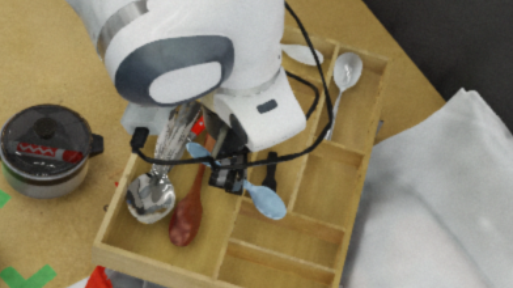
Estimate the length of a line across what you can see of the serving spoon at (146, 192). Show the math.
Physical span ~ 5.8 cm
Edge pixels: (126, 192), (172, 192)
Span in pixels = 172 - 126 = 46 px
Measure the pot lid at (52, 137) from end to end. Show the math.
Physical span ~ 12.0 cm
Edge pixels: (2, 150), (90, 129)
Span in pixels = sqrt((90 - 2)**2 + (150 - 129)**2) = 90 px
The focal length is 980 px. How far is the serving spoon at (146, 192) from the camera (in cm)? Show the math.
Distance = focal length * physical span / span in pixels = 980 * 5.8 / 46 = 123.6 cm
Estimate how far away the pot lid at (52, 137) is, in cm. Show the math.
Distance = focal length * physical span / span in pixels = 980 * 12.0 / 90 = 130.7 cm
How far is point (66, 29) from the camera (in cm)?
155.4
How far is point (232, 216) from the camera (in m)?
1.236
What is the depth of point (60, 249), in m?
1.337
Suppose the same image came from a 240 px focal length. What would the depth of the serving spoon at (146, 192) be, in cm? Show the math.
Distance = focal length * physical span / span in pixels = 240 * 5.8 / 46 = 30.3 cm
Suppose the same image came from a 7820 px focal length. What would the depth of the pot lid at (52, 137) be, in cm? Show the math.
Distance = focal length * physical span / span in pixels = 7820 * 12.0 / 90 = 1042.7 cm
